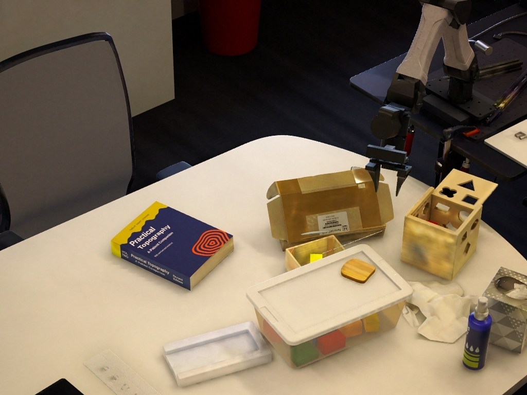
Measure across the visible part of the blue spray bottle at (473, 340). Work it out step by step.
True span ~ 5.0 cm
Opposite edges: (465, 339), (488, 343)
Span in the image = sqrt((488 - 465)**2 + (343 - 339)**2) = 23 px
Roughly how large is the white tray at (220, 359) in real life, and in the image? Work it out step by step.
True span ~ 22.1 cm
Opposite edges: (169, 367), (263, 339)
Span in the image = sqrt((263 - 169)**2 + (367 - 339)**2) = 98 px
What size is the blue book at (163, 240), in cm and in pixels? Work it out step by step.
True span ~ 24.9 cm
Opposite edges: (128, 224), (217, 265)
Span in the image = sqrt((217 - 128)**2 + (265 - 224)**2) = 98 px
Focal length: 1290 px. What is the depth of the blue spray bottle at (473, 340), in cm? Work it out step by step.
Distance from the camera = focal length * true span / span in the image = 1290 * 5.0 / 23 = 280.4 cm
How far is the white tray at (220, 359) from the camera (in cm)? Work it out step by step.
Distance from the camera = focal length * true span / span in the image = 1290 * 22.1 / 98 = 290.9 cm
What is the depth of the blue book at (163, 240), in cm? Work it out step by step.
Distance from the camera = focal length * true span / span in the image = 1290 * 24.9 / 98 = 327.8 cm
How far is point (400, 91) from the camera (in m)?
2.990
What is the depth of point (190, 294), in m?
3.059
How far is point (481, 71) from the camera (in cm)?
351.9
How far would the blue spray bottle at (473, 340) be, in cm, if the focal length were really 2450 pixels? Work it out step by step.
Distance from the camera = focal length * true span / span in the image = 2450 * 5.0 / 23 = 532.6 cm
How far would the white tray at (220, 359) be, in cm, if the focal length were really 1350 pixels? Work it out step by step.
Distance from the camera = focal length * true span / span in the image = 1350 * 22.1 / 98 = 304.4 cm
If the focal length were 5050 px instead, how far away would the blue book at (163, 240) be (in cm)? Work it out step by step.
Distance from the camera = focal length * true span / span in the image = 5050 * 24.9 / 98 = 1283.1 cm
